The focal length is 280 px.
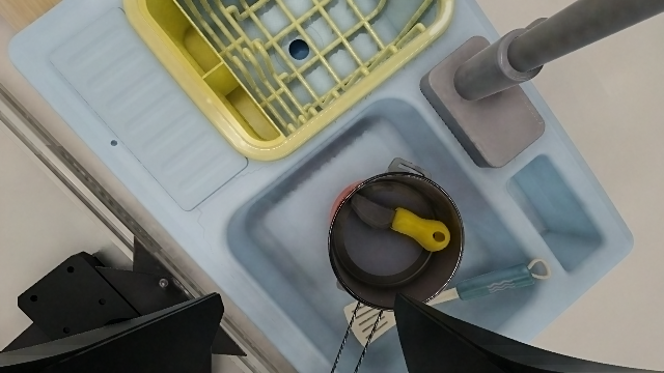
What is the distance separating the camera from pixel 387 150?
0.265 meters

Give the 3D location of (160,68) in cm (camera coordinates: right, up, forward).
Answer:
(-11.1, 7.6, 17.9)

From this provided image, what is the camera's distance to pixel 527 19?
314 millimetres

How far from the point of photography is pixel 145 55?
0.177m

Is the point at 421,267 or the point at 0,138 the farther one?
the point at 0,138

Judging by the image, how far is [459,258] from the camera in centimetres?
19.6

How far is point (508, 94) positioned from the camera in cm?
19.2

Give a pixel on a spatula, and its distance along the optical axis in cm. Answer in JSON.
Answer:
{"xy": [486, 285], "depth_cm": 22.6}

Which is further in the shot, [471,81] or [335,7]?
[335,7]

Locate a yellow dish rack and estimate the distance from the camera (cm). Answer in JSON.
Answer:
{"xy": [221, 106], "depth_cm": 18.1}

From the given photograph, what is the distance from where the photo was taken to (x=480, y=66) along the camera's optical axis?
15.8cm

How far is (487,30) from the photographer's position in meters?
0.204

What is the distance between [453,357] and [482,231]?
222mm

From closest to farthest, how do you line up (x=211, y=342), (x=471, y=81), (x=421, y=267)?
(x=211, y=342) < (x=471, y=81) < (x=421, y=267)

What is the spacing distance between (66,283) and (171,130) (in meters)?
0.196

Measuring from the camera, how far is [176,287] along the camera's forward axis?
26.3cm

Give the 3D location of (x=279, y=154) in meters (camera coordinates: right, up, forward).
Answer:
(-0.035, 0.021, 0.186)

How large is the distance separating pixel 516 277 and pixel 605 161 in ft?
0.804

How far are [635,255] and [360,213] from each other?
395 millimetres
